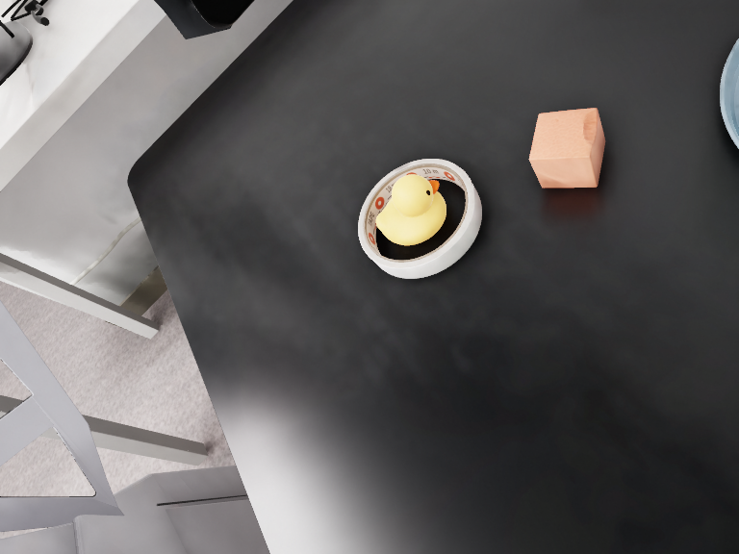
How far is the yellow toy duck at (x=409, y=217) from me, looking through this camera? Tell me briefly.
Looks like 0.341 metres.
Please give distance of the yellow toy duck at (x=409, y=217) from the spot at pixel (x=478, y=400). Tell me briefly.
Just about 0.129 metres.
Which object lies further away from the lens, the white tape roll at (x=420, y=267) or the spot at pixel (x=274, y=270)? Answer in a sentence.
The spot at pixel (x=274, y=270) is the farther one.
I'd like the distance from the camera to the spot at pixel (x=616, y=102). Answer in a sentence.
It's roughly 0.326 metres from the lens.
How far is the white tape roll at (x=420, y=267) to the orange block at (x=577, y=151)? Tell me briefly.
0.117 metres or so.
Along the viewing direction, how far away is the spot at pixel (x=441, y=391)? Answer in a sentence.
It's 0.303 metres away.
Find the distance between the spot at pixel (x=616, y=102) and the spot at pixel (x=274, y=270). Tell me briefly.
Roughly 0.281 metres.
how far away is the spot at pixel (x=441, y=391) from the spot at pixel (x=432, y=462)
Tell me briefly.
Just about 0.041 metres.
